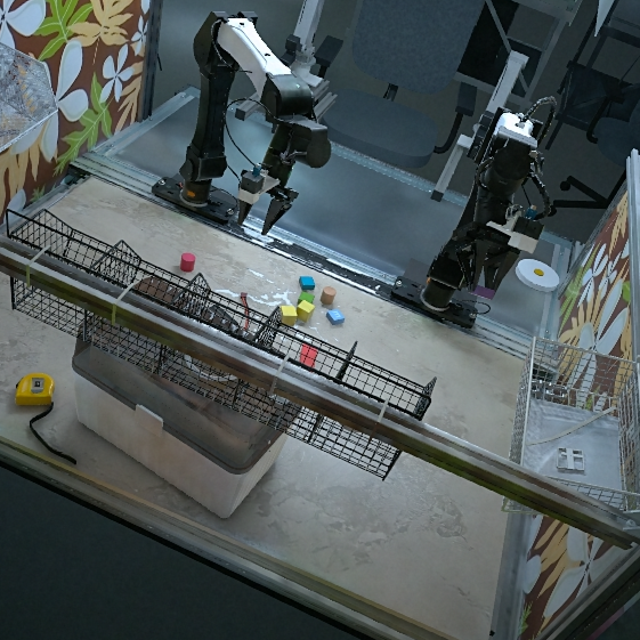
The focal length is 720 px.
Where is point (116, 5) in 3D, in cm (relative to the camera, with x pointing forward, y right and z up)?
(156.6, -44.4, 68.9)

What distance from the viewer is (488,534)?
1213mm

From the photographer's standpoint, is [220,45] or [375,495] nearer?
[375,495]

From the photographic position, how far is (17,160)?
149.2 centimetres

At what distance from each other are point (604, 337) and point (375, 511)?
53.6 cm

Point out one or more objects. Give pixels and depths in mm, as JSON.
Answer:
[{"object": "black wire basket", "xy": [237, 388], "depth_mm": 890}, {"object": "white mesh basket", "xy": [39, 107], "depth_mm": 1281}, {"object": "yellow tape measure", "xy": [30, 395], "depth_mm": 1161}, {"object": "white wire basket", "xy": [527, 370], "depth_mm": 991}, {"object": "white disc", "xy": [537, 272], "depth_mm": 1819}]

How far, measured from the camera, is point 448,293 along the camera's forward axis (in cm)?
157.7

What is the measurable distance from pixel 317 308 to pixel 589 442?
28.09 inches

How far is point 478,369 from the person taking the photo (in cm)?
152.2

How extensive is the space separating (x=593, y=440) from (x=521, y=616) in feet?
1.278

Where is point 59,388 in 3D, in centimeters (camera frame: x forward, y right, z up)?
(121.3, -43.8, -11.5)

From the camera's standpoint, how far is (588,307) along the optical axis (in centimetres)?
151.8

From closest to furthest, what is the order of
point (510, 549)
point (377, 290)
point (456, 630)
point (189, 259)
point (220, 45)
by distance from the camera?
1. point (456, 630)
2. point (510, 549)
3. point (220, 45)
4. point (189, 259)
5. point (377, 290)

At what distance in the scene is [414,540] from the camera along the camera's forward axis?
1.168m

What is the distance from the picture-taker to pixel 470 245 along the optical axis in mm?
1108

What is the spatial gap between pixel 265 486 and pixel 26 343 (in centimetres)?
49.2

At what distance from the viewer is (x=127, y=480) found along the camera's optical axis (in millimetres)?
1117

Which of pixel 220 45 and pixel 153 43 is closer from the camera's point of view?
pixel 220 45
